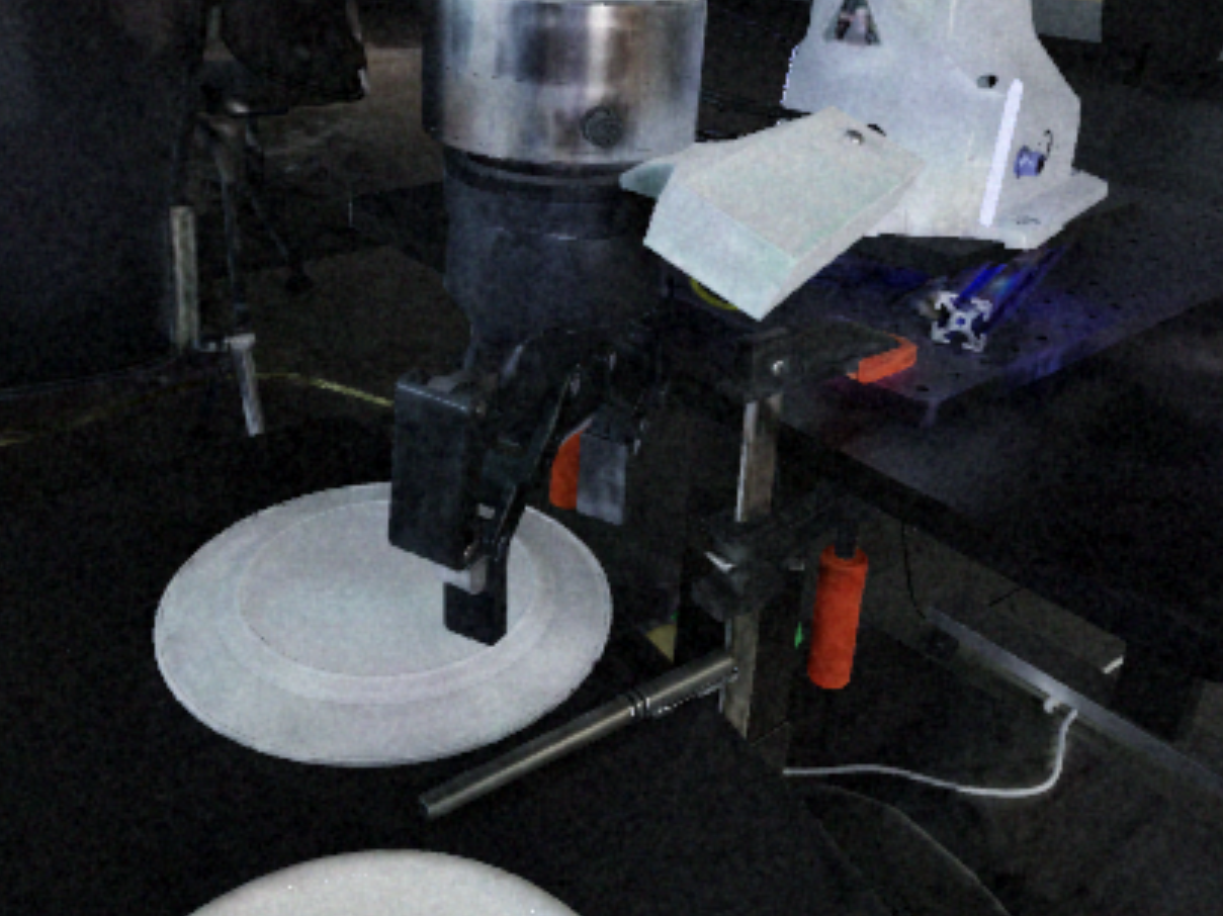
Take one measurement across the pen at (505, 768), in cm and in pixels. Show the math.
Actual span ≈ 8.5 cm
Opposite edges: (418, 812), (627, 707)
Span in the image = sqrt((627 - 418)^2 + (812 - 707)^2) = 234 px
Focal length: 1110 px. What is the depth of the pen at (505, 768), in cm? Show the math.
Distance = focal length * actual span / span in the image = 1110 * 8.5 / 234 = 40.3 cm
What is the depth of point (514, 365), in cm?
35.3
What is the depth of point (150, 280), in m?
1.402
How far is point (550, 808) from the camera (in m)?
0.379
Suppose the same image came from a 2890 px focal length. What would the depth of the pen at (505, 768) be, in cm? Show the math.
Distance = focal length * actual span / span in the image = 2890 * 8.5 / 234 = 105.0 cm
